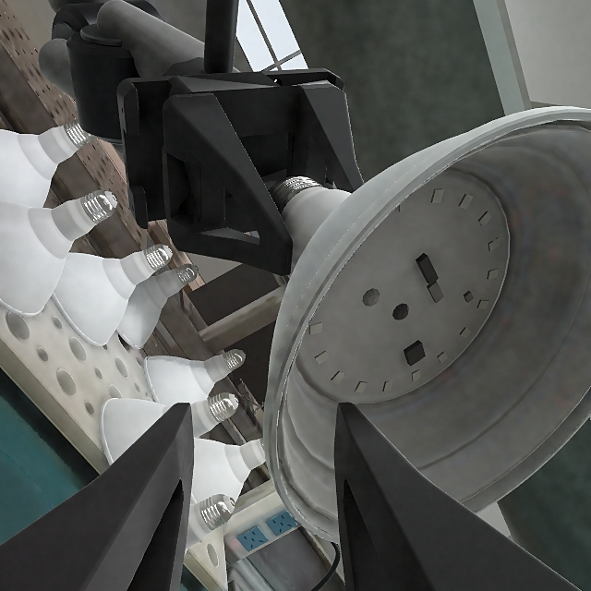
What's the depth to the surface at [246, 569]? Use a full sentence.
From the lens, the surface at [246, 569] is about 84.7 centimetres away.
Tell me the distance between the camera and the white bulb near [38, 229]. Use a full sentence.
The image puts the white bulb near [38, 229] at a depth of 49.2 centimetres.
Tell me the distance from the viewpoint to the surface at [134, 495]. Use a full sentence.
The surface at [134, 495] lies at roughly 7.1 centimetres from the camera.
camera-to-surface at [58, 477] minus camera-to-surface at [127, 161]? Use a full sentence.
How much farther the surface at [58, 477] is than the surface at [127, 161] from the camera: 25.4 centimetres.
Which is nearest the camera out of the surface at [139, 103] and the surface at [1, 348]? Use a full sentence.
When the surface at [139, 103] and the surface at [1, 348] are compared by distance to the camera, the closer is the surface at [139, 103].
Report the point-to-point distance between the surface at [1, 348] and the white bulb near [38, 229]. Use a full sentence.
The straight-line distance between the surface at [1, 348] and the white bulb near [38, 229] is 10.7 centimetres.
